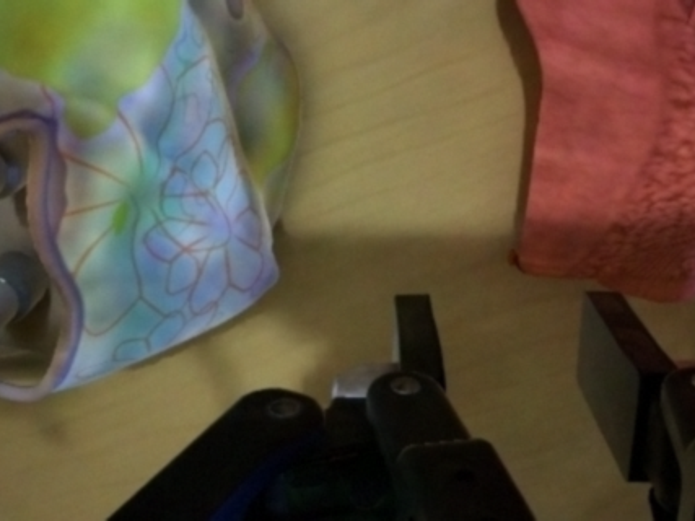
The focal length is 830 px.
Operator: Estimate the camera's range to the point at (28, 422). (in cm) Round it. Digits only.
Robot: 35
Operator: Guess how far the point at (165, 337) is from the lens. (in cm) Round it. Digits only.
Robot: 25
Operator: How far from the camera would you say the point at (563, 235) is? (in cm) Round it. Digits only.
Robot: 27
Operator: From this vantage point, how far off is the point at (450, 422)? (in cm) Round it. Digits only.
Robot: 12
Operator: Please identify which of the point at (391, 419) and the point at (31, 204) is nearest the camera.
Robot: point at (391, 419)
Operator: Distance from camera to the point at (303, 205): does it exceed 60 cm?
Robot: no
